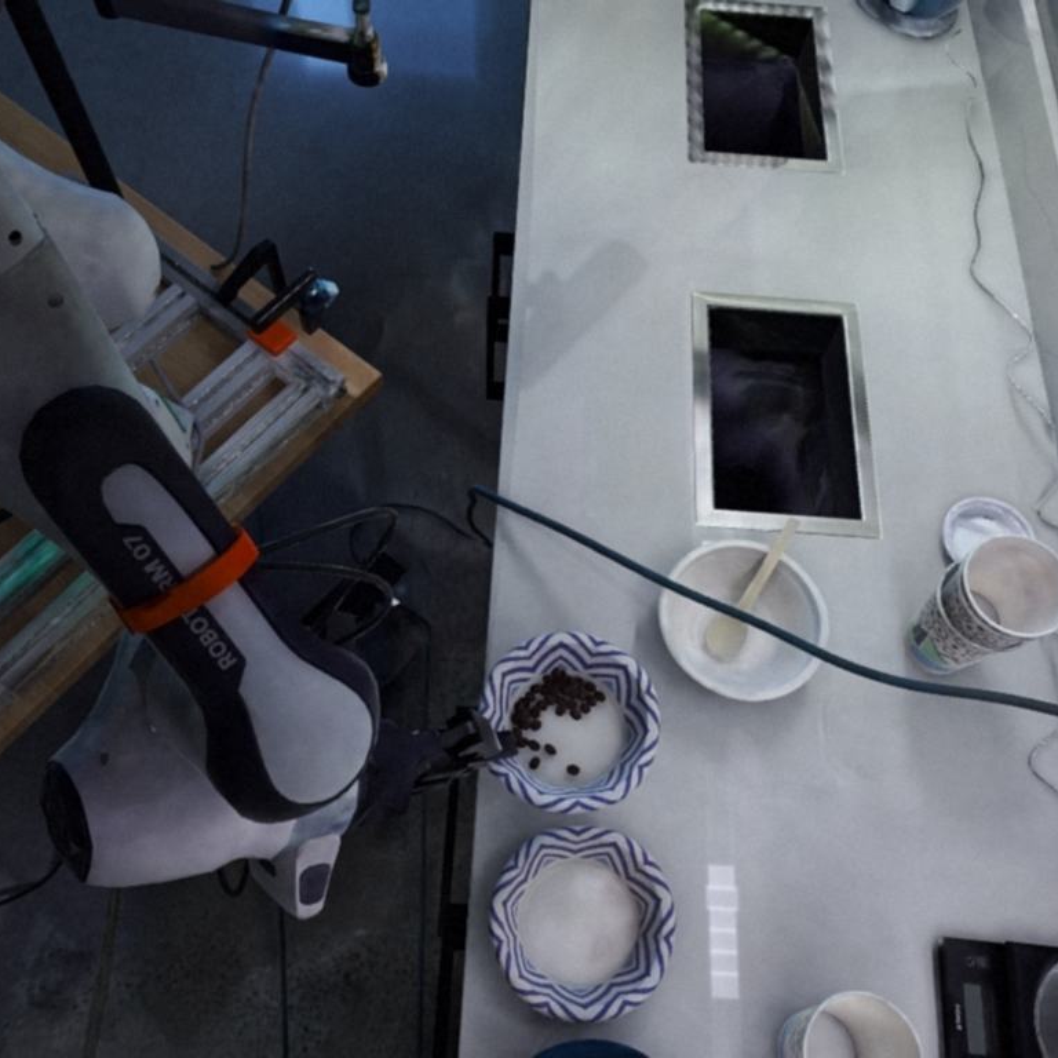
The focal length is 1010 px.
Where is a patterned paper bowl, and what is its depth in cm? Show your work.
Pixel: (572, 930)
Endpoints: (489, 924), (676, 924)
Size in the image = 676 - 489 = 187 px
Real size ≈ 15.2 cm
Distance from the camera = focal length · real size / size in the image = 1010 · 15.2 / 187 = 82.1 cm
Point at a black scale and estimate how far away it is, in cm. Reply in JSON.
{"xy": [992, 974], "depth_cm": 83.3}
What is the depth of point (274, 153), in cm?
232.0
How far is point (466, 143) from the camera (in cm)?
235.8
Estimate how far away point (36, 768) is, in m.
1.72
